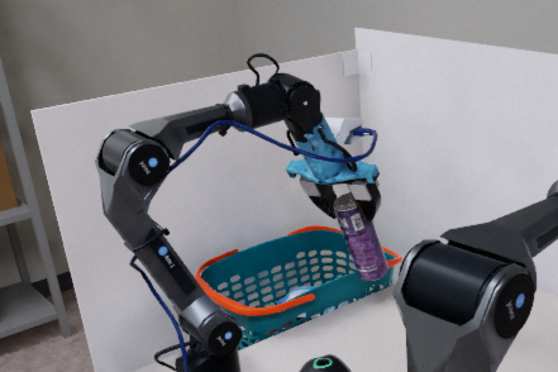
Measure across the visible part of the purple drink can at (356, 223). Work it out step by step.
Real size ≈ 16.1 cm
Opposite edges: (345, 193), (377, 279)
Apparent size = √((377 − 345)² + (279 − 193)²) = 92 px
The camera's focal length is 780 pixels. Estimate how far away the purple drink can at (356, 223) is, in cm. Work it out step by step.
Distance from the camera = focal length × real size ÷ apparent size = 780 × 16.1 ÷ 92 = 136.5 cm
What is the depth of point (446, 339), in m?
0.60
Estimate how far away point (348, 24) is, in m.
3.00
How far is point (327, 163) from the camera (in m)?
1.20
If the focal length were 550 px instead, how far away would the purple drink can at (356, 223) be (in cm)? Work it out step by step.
Distance from the camera = focal length × real size ÷ apparent size = 550 × 16.1 ÷ 92 = 96.2 cm
